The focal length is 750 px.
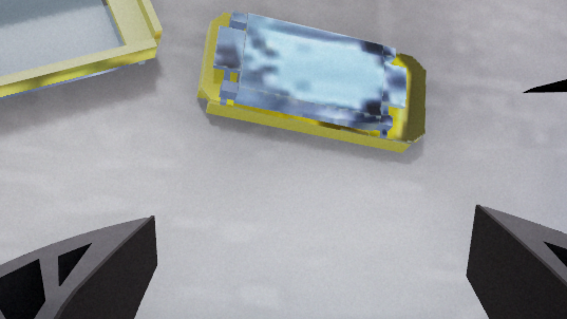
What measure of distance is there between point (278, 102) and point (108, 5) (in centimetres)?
5.1

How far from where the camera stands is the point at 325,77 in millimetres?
195

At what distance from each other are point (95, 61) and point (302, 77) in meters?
0.052

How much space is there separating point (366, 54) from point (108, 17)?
69 mm

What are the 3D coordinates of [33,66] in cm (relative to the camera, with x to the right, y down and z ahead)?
(-6.2, -2.3, 18.5)

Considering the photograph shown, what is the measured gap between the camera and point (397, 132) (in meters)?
0.202

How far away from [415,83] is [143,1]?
0.253 feet

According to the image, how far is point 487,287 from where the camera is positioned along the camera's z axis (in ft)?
0.444

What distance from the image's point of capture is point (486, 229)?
13.5 centimetres

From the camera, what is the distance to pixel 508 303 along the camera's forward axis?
0.127 metres

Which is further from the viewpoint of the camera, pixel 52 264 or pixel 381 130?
pixel 381 130

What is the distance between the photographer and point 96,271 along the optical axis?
11.1 centimetres

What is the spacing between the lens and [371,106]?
196 mm

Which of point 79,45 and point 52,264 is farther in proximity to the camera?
point 79,45

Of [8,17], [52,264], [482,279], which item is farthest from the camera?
[8,17]

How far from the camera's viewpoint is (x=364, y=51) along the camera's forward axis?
203 mm

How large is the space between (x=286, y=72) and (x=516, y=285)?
0.089m

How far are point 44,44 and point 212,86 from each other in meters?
0.043

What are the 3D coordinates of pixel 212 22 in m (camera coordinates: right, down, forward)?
(-0.019, -0.036, 0.199)

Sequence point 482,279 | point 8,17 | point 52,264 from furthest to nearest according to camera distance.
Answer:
1. point 8,17
2. point 482,279
3. point 52,264

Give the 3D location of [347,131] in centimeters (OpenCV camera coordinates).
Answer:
(1.7, -0.7, 19.8)

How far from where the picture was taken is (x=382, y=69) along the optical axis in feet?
0.658

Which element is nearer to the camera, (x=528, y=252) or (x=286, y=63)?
(x=528, y=252)
